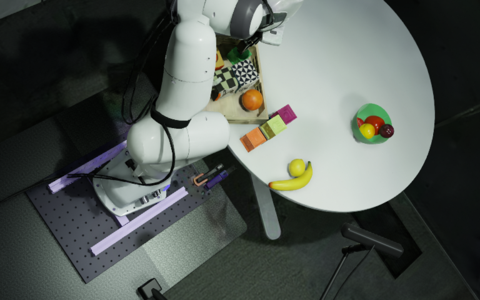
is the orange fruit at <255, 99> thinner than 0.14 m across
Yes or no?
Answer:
yes
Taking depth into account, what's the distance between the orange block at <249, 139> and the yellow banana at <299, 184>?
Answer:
approximately 0.2 m
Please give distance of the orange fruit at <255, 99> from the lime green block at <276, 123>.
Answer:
approximately 0.1 m
